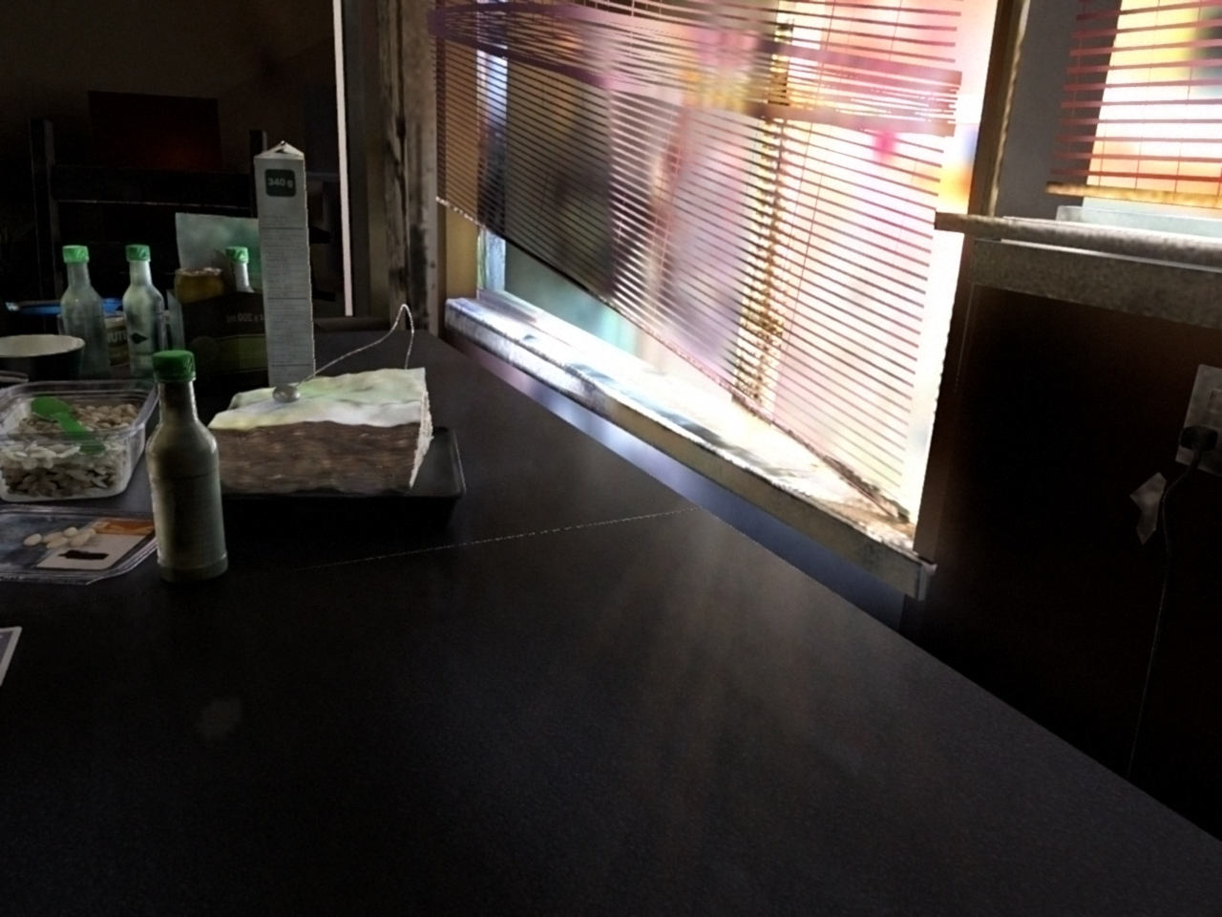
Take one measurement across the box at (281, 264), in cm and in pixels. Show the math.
Physical size ≈ 4.6 cm
Edge pixels: (261, 266), (309, 262)
Size in the image = √((309 − 261)² + (266 − 262)²) = 48 px
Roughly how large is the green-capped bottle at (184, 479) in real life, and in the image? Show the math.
Physical size ≈ 14.8 cm
Edge pixels: (173, 380), (196, 582)
Size in the image = √((196 − 173)² + (582 − 380)²) = 203 px
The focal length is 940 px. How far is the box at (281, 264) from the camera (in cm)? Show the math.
Distance = focal length × physical size / size in the image = 940 × 4.6 / 48 = 90.1 cm
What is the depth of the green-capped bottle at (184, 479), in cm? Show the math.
Distance = focal length × physical size / size in the image = 940 × 14.8 / 203 = 68.5 cm
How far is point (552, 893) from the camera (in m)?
0.42
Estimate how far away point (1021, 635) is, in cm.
120.9
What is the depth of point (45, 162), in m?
1.67
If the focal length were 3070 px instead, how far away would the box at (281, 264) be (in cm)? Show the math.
Distance = focal length × physical size / size in the image = 3070 × 4.6 / 48 = 294.2 cm
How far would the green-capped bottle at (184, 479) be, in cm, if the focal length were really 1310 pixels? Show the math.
Distance = focal length × physical size / size in the image = 1310 × 14.8 / 203 = 95.5 cm
